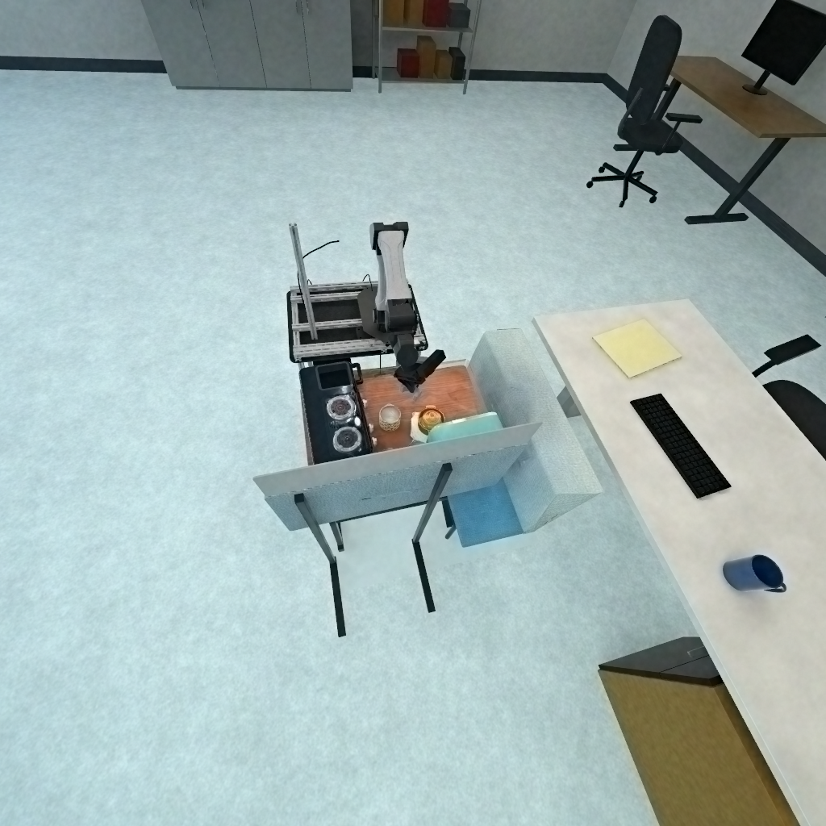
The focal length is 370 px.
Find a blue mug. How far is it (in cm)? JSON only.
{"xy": [748, 571], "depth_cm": 94.6}
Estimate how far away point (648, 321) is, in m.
1.53
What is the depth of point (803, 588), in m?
1.02
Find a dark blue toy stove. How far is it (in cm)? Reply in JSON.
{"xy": [319, 390], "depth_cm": 119.3}
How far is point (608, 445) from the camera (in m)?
1.20
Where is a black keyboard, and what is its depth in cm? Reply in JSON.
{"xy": [651, 406], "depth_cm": 127.4}
